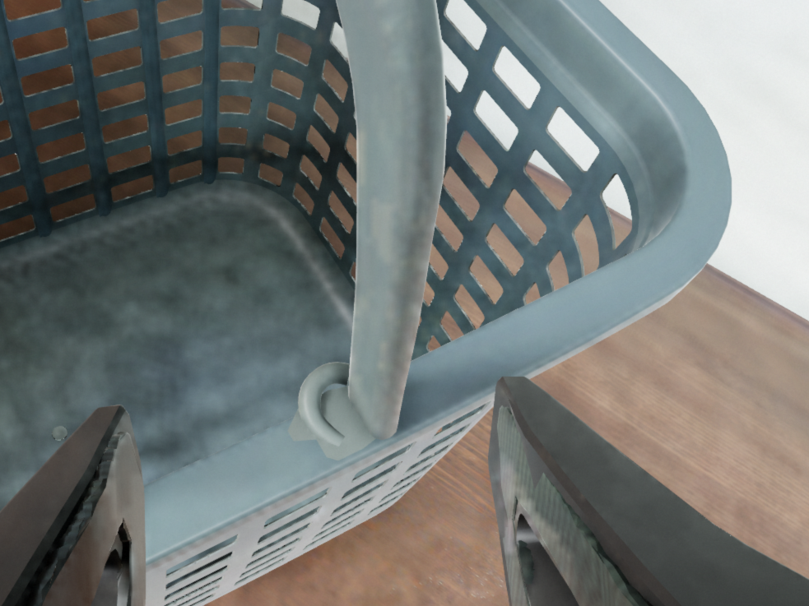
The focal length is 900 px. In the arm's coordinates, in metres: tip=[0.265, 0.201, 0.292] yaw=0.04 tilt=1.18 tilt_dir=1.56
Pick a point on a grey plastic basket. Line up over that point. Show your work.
Grey plastic basket: pixel (225, 363)
Where the gripper would land: below the picture
Error right in the picture ≈ 0.002 m
Error up in the picture ≈ 0.196 m
Picture right, in the arm's axes = (cos(yaw), sin(yaw)) = (cos(0.04), sin(0.04)) = (0.999, 0.040)
Picture up, in the arm's axes = (-sin(yaw), cos(yaw)) = (-0.040, 0.999)
Move = error right × picture right + error up × picture up = 0.002 × (0.999, 0.040) + 0.196 × (-0.040, 0.999) = (-0.006, 0.196) m
Target = tip + move = (0.265, 0.201) + (-0.006, 0.196) = (0.259, 0.397) m
Length of the move = √((-0.006)² + 0.196²) = 0.196 m
Lined up already (within 0.02 m)? 0.196 ≥ 0.02, so no
